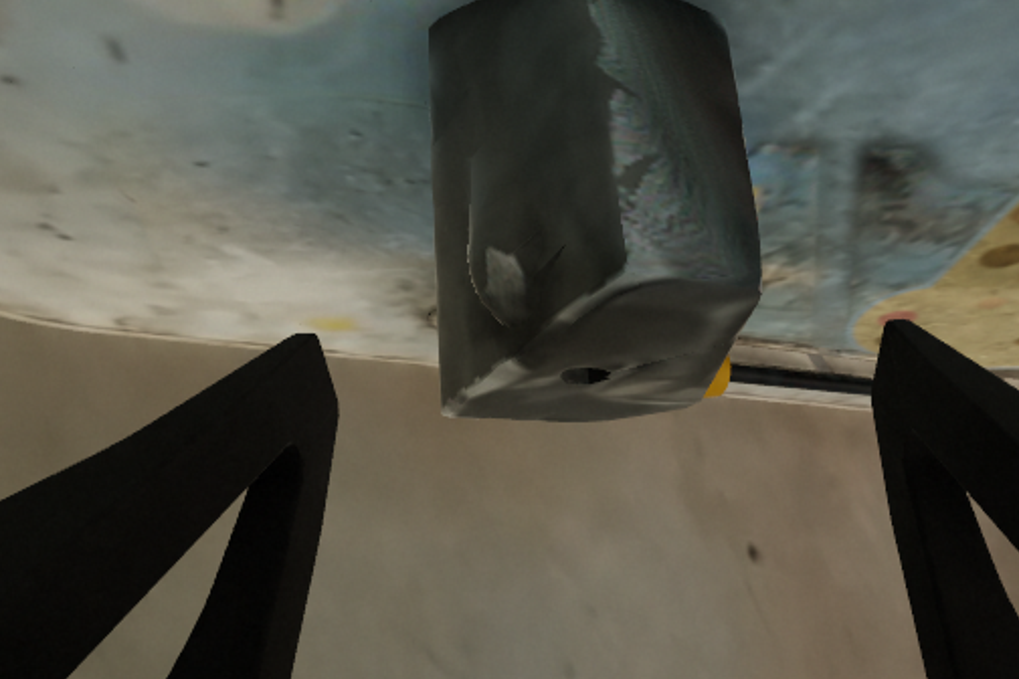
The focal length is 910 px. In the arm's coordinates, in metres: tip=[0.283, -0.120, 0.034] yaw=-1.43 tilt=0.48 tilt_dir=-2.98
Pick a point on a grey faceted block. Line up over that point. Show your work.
Grey faceted block: at (583, 132)
Spot straight below the gripper: (600, 284)
Gap right in the picture ≈ -0.002 m
Gap up in the picture ≈ 0.002 m
Picture right, in the arm's axes = (cos(yaw), sin(yaw)) = (cos(-1.43), sin(-1.43)) = (0.140, -0.990)
Picture up, in the arm's axes = (-sin(yaw), cos(yaw)) = (0.990, 0.140)
Move = gap right × picture right + gap up × picture up = -0.002 × (0.140, -0.990) + 0.002 × (0.990, 0.140) = (0.002, 0.002) m
Target = tip + move = (0.283, -0.120) + (0.002, 0.002) = (0.285, -0.118) m
Distance to move = √(0.002² + 0.002²) = 0.003 m
Lined up to begin with (within 0.02 m)? 0.003 < 0.02, so yes
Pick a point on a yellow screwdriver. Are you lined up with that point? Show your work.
Yellow screwdriver: at (787, 376)
Spot straight below the gripper: (600, 284)
Gap right in the picture ≈ 0.058 m
Gap up in the picture ≈ -0.186 m
Picture right, in the arm's axes = (cos(yaw), sin(yaw)) = (cos(-1.43), sin(-1.43)) = (0.140, -0.990)
Picture up, in the arm's axes = (-sin(yaw), cos(yaw)) = (0.990, 0.140)
Move = gap right × picture right + gap up × picture up = 0.058 × (0.140, -0.990) + (-0.186) × (0.990, 0.140) = (-0.176, -0.083) m
Target = tip + move = (0.283, -0.120) + (-0.176, -0.083) = (0.107, -0.203) m
Distance to move = √((-0.176)² + (-0.083)²) = 0.195 m
Lined up (within 0.02 m)? 0.195 ≥ 0.02, so no
